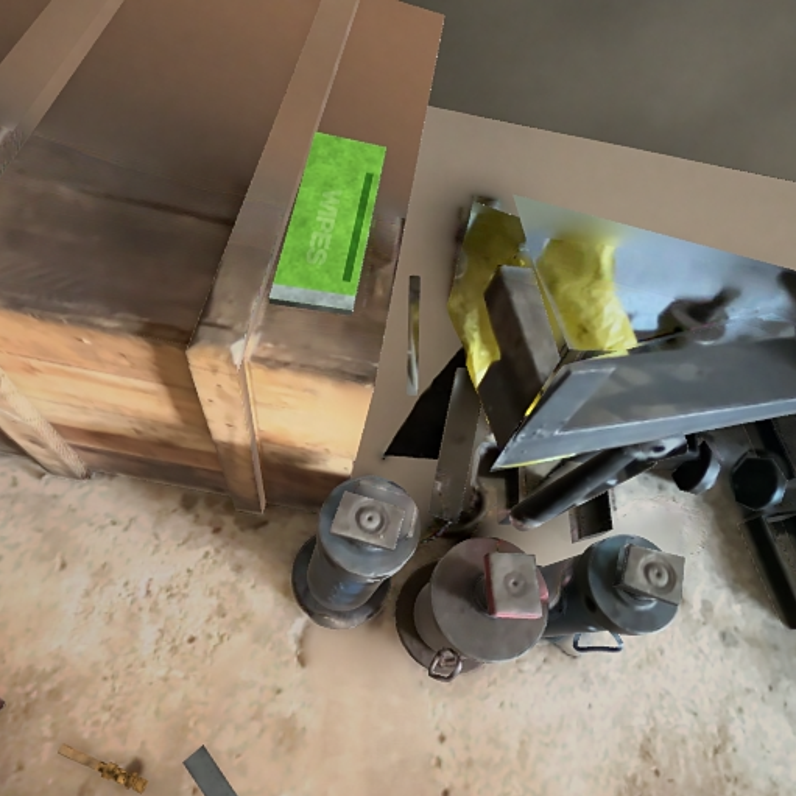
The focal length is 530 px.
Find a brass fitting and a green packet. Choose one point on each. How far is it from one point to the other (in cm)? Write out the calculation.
Brass fitting: pixel (133, 781), depth ≈ 61.4 cm
Green packet: pixel (329, 235), depth ≈ 50.8 cm
Gap in the image plane ≈ 63.5 cm
Depth gap = 61.4 − 50.8 = 10.6 cm
Total distance = √(gap in the image plane² + depth gap²) = √(63.5² + 10.6²) = 64.4 cm
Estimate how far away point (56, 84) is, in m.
0.520
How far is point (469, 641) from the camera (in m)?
0.532
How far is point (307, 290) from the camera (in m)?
0.477
